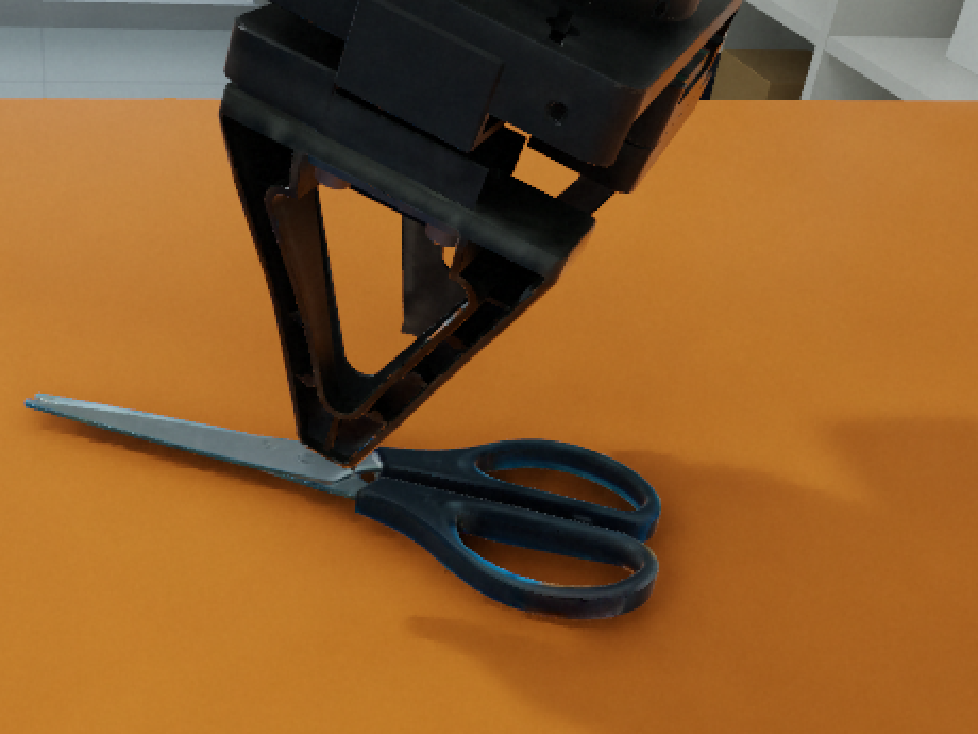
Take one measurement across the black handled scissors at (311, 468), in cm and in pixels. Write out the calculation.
True size: about 16.4 cm
Edges: (27, 397), (654, 554)
Size in pixels = sqrt((654 - 27)^2 + (554 - 397)^2) = 646 px
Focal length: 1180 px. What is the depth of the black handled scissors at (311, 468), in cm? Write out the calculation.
Distance = focal length * true size / size in pixels = 1180 * 16.4 / 646 = 30.0 cm
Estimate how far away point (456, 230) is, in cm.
18.7
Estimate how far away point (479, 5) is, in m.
0.17
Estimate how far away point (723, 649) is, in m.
0.27
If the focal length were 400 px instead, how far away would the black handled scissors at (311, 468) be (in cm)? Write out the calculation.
Distance = focal length * true size / size in pixels = 400 * 16.4 / 646 = 10.2 cm
